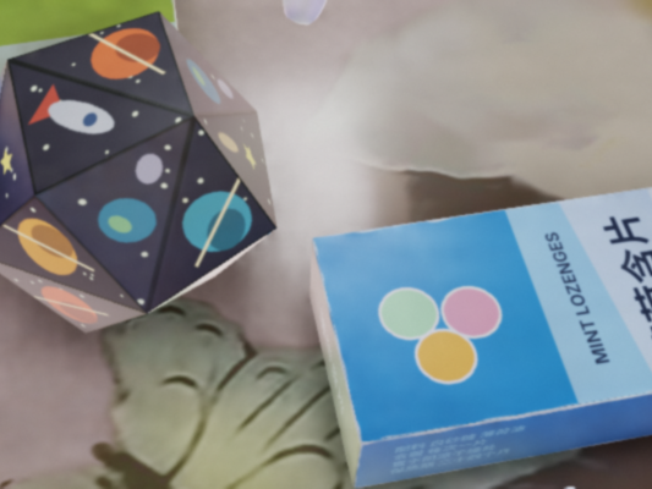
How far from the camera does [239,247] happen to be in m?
0.21

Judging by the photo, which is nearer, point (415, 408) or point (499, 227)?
point (415, 408)

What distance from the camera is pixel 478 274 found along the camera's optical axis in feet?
0.70

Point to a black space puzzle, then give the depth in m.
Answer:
[121,227], 0.191 m

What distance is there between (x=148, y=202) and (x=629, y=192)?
112 millimetres

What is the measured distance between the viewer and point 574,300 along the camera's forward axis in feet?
0.69

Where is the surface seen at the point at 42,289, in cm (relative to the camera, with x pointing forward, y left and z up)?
(20.9, 6.2, -1.0)

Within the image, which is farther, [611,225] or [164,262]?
[611,225]

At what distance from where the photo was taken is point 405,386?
0.646 ft

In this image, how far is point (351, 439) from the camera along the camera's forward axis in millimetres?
200

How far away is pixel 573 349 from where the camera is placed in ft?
0.67

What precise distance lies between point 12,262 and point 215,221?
0.144ft

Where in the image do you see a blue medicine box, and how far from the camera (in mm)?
(471, 307), 208 mm

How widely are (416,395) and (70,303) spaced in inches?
3.06

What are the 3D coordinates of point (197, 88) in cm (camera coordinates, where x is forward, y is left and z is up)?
(20.2, 2.7, 3.2)

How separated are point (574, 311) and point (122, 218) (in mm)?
97

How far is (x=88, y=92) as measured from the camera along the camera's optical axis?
0.19 metres

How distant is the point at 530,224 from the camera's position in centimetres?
22.1
